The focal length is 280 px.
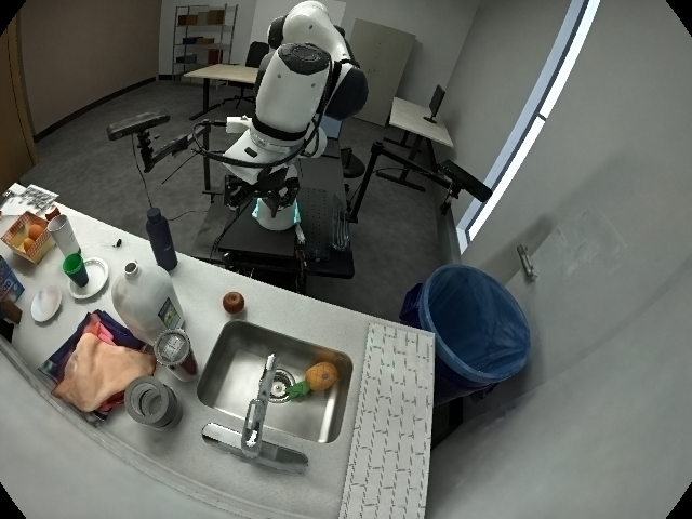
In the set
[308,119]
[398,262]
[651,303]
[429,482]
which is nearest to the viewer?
[308,119]

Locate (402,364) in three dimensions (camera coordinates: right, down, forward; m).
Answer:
(0.166, 0.308, 0.780)

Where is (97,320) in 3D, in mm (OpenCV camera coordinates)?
(-696, 171, 567)

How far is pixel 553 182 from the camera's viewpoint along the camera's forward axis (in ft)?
3.98

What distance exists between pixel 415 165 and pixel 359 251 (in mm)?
1437

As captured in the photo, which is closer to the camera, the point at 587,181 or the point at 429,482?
the point at 429,482

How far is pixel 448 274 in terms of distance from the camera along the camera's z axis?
1195 mm

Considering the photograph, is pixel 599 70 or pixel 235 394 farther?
pixel 599 70

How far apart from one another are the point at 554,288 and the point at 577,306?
191 millimetres

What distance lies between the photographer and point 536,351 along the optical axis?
1.04 meters

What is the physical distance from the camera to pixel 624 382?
397mm

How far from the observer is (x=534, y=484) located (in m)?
0.36

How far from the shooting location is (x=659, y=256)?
519 millimetres

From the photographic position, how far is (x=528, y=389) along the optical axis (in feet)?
3.28

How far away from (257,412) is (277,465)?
0.475 ft

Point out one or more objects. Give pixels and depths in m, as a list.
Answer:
- printed sheets [41,195]: 0.802 m
- white brick pattern mat [395,482]: 0.539 m
- red tumbler [185,369]: 0.533 m
- dark blue cloth [58,359]: 0.415 m
- blue trash bin [492,354]: 1.207 m
- light orange cloth [112,369]: 0.483 m

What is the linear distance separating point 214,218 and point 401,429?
99.2 centimetres

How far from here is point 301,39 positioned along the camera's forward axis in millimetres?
460
